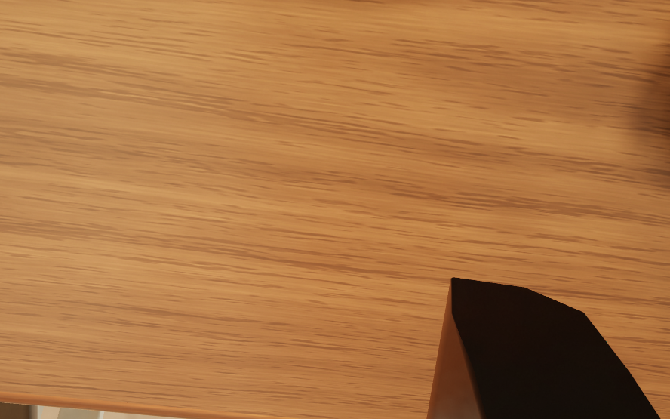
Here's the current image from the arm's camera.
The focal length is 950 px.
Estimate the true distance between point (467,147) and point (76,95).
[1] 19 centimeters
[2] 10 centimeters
2
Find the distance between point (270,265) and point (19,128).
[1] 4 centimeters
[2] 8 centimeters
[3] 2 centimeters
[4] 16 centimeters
2
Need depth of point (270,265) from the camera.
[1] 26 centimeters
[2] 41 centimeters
1
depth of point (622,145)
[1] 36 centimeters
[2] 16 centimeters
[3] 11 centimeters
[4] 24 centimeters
4
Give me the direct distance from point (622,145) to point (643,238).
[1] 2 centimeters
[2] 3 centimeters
2
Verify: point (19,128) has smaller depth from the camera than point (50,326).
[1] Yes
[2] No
1
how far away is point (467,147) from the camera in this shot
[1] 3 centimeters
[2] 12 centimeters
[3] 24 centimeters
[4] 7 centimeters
3
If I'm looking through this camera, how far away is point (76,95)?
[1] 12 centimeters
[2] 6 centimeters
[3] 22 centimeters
3
